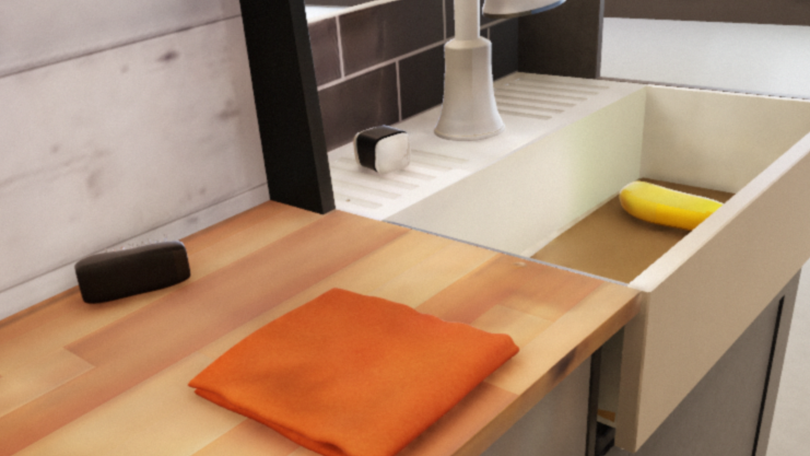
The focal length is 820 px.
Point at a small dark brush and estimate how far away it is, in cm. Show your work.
Position in the image: (139, 275)
Opposite edges: (78, 283), (188, 257)
Apparent span = sqrt((188 - 78)^2 + (283 - 257)^2) = 113 px
Physical span: about 5.9 cm
Distance from the camera = focal length * physical span / apparent span = 820 * 5.9 / 113 = 42.8 cm
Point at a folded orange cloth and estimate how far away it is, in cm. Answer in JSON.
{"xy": [282, 375], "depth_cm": 34.8}
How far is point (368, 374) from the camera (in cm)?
34.2
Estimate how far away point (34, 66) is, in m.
0.42
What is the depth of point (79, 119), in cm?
44.6
